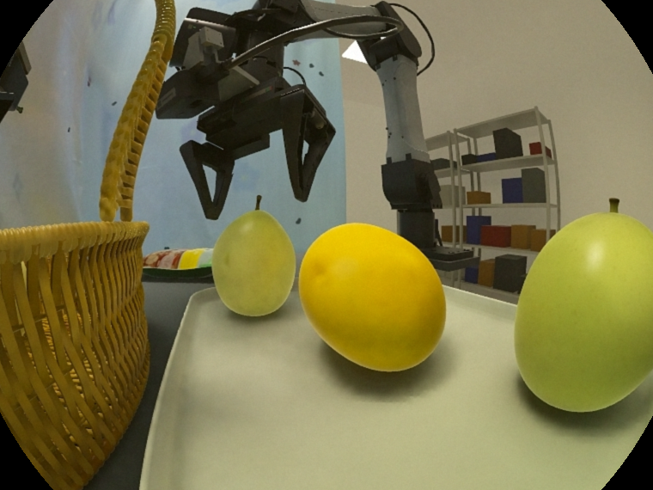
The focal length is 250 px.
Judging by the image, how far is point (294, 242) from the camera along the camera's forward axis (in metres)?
0.616

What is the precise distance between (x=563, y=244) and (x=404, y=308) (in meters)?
0.065

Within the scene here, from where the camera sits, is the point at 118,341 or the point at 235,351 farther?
the point at 235,351

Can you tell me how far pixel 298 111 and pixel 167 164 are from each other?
0.538 meters

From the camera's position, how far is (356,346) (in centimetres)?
9.0

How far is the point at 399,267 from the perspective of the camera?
100 millimetres

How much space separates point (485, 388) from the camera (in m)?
0.085

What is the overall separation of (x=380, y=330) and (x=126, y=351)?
107 millimetres

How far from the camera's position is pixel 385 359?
0.295 feet

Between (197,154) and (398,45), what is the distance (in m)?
0.368

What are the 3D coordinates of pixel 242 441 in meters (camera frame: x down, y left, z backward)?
(0.069, 0.030, -0.067)

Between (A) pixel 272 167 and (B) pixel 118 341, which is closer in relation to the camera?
(B) pixel 118 341

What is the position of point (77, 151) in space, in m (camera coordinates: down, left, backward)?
(-0.198, 0.530, -0.326)

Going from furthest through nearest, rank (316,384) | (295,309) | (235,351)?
(295,309)
(235,351)
(316,384)

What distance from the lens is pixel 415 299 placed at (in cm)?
9.3

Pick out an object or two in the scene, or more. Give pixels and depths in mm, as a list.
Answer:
- pale green pear (585, 289): 45 mm
- yellow-orange fruit (380, 281): 95 mm
- wicker handbasket (56, 336): 36 mm

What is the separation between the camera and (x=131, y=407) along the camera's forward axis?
0.229 feet

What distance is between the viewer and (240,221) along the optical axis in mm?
187
